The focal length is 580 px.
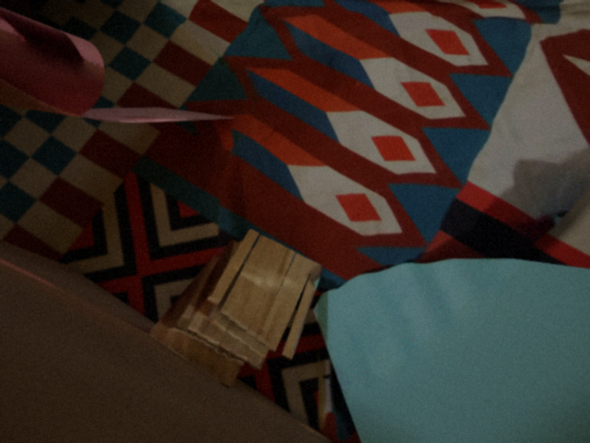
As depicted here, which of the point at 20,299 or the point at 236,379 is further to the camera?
the point at 236,379

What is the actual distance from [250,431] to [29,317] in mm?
143

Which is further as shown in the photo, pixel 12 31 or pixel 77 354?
pixel 12 31

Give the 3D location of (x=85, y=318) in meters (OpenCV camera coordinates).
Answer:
(-0.128, 0.059, 0.356)

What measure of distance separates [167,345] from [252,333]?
7.5 cm

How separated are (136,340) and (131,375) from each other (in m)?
0.121

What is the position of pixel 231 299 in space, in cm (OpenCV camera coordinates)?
(-5.6, 6.9, 51.8)

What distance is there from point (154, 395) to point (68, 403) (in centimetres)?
9.0

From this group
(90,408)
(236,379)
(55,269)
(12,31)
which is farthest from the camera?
(236,379)

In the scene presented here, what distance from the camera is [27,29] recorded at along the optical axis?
40.2cm

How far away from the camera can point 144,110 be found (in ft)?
1.963

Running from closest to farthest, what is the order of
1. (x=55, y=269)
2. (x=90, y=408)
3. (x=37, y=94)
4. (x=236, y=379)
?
(x=90, y=408)
(x=37, y=94)
(x=55, y=269)
(x=236, y=379)

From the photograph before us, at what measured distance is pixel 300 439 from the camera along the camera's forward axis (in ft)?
1.414

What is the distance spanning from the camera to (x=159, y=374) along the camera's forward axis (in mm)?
332

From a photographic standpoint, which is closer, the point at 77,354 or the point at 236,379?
the point at 77,354

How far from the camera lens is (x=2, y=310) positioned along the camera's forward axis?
0.816 ft

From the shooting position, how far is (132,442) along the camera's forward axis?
0.621 feet

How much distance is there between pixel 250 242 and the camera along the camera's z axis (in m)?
0.576

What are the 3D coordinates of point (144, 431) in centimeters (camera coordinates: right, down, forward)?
(-5.4, 7.5, 20.9)

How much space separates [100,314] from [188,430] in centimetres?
18.9

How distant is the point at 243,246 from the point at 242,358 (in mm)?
125

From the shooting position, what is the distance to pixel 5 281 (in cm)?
31.4

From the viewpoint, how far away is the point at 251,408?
1.408 feet
